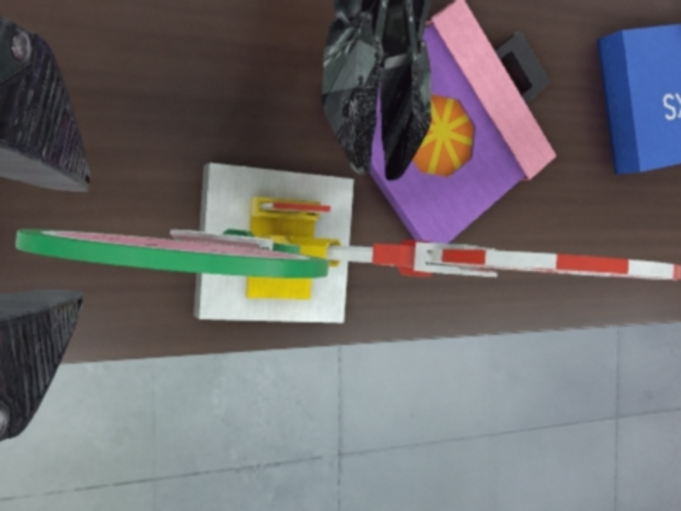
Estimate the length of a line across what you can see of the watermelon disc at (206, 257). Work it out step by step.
True size ~ 12.1 cm
Edges: (15, 240), (328, 269)
Size in the image = sqrt((328 - 15)**2 + (269 - 240)**2) = 314 px
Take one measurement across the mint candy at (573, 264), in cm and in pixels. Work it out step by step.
True size ~ 12.3 cm
Edges: (432, 255), (680, 271)
Size in the image = sqrt((680 - 432)**2 + (271 - 255)**2) = 249 px
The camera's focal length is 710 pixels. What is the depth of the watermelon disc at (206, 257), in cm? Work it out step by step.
Depth = focal length * true size / size in the image = 710 * 12.1 / 314 = 27.4 cm
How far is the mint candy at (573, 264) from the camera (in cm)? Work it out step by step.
Depth = focal length * true size / size in the image = 710 * 12.3 / 249 = 35.1 cm
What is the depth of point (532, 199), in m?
0.64
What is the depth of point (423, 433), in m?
1.63
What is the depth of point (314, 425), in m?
1.53
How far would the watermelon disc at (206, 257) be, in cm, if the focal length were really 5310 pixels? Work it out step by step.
Depth = focal length * true size / size in the image = 5310 * 12.1 / 314 = 204.6 cm
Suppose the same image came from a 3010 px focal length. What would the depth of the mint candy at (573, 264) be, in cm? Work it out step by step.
Depth = focal length * true size / size in the image = 3010 * 12.3 / 249 = 148.7 cm
